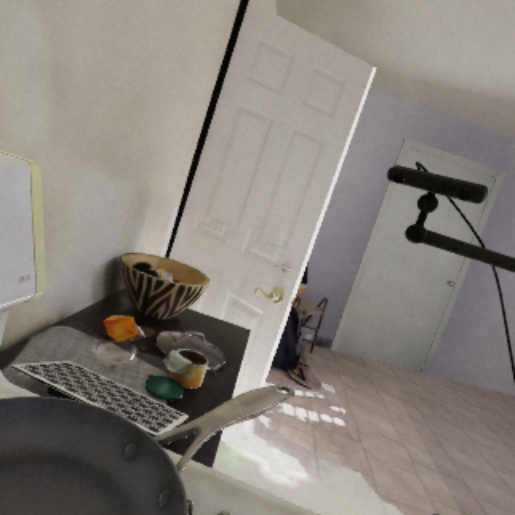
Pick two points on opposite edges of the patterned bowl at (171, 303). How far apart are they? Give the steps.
Real span ~ 24.6 cm
Edge pixels: (121, 278), (198, 297)
Span in pixels = sqrt((198 - 121)**2 + (297 - 278)**2) = 79 px
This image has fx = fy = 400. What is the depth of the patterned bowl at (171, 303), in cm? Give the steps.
Distance = focal length * real span / span in pixels = 400 * 24.6 / 79 = 124.6 cm
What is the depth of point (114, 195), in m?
1.182
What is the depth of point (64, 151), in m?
0.876
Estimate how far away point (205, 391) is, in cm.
95.6
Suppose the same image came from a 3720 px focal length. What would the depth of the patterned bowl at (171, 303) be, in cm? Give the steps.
Distance = focal length * real span / span in pixels = 3720 * 24.6 / 79 = 1158.4 cm
